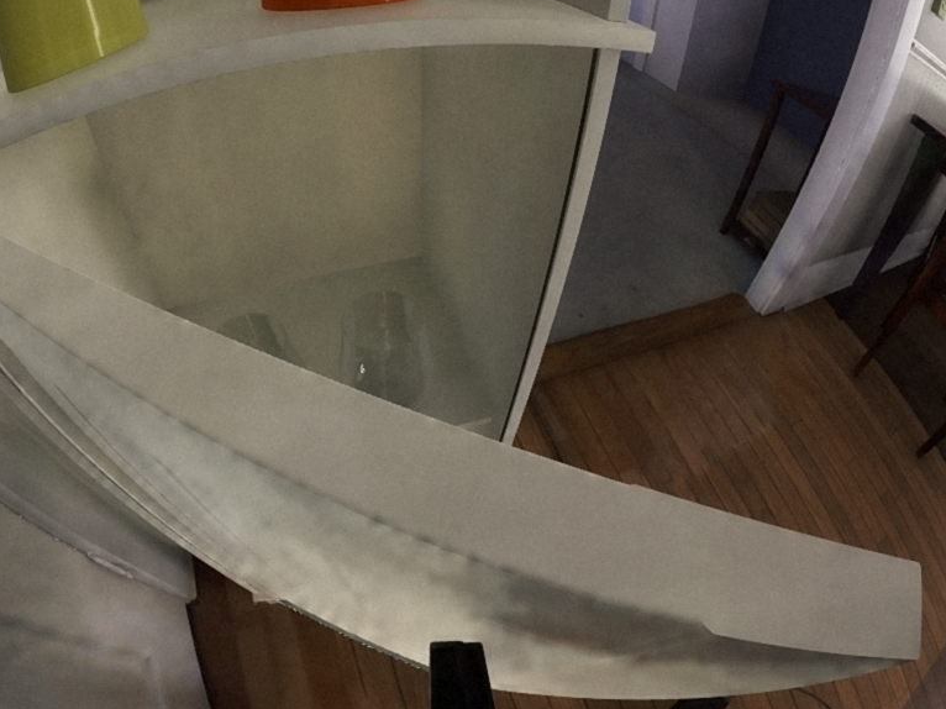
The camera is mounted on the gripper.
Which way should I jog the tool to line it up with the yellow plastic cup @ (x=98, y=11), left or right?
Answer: left
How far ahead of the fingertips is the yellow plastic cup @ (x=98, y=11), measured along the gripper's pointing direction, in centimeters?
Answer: approx. 7.4 centimeters
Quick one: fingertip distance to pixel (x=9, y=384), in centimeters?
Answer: approx. 29.3 centimeters
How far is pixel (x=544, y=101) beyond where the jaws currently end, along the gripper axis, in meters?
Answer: approx. 0.178 meters
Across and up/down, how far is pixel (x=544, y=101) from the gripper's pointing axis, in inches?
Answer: right 2.5 inches, up 7.2 inches
